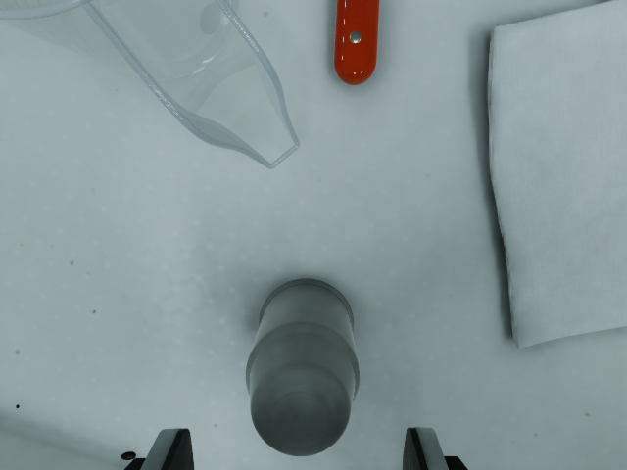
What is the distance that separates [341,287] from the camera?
0.576ft

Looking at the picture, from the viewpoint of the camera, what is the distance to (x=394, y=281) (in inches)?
6.88

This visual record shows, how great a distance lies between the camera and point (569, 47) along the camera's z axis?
15.1 cm

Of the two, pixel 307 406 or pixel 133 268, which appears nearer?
pixel 307 406

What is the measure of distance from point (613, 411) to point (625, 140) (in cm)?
13.0

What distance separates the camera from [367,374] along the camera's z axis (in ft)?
0.597

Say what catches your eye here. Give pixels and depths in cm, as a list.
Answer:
- red handled utensil (357,48): 14.9 cm
- grey spice shaker (311,418): 10.7 cm

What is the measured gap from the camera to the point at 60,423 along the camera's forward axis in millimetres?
187

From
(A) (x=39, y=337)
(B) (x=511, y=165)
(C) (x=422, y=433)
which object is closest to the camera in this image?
(C) (x=422, y=433)

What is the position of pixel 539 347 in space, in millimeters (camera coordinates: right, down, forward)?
(108, 54, 179)

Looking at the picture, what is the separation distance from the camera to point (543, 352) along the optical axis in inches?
7.06

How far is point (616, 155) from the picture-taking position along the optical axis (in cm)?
16.0

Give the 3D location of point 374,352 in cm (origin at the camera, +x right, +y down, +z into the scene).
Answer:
(2.9, 5.6, 18.0)

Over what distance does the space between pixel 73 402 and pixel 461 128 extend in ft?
0.739

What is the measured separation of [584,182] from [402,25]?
10.3cm

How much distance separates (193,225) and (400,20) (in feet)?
0.415

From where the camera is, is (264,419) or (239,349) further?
(239,349)

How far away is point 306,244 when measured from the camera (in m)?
0.173
